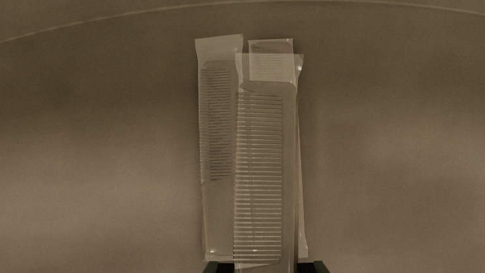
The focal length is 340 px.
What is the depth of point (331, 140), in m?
0.234
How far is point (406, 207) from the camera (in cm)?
22.7
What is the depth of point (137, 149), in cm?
23.4
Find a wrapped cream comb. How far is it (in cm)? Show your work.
Position in the image: (264, 255)
Edge pixels: (233, 174), (298, 175)
Apparent span = √((298 − 233)² + (175 − 174)²) = 65 px
Actual span ≈ 3.0 cm
Distance = focal length × actual span / apparent span = 340 × 3.0 / 65 = 15.7 cm
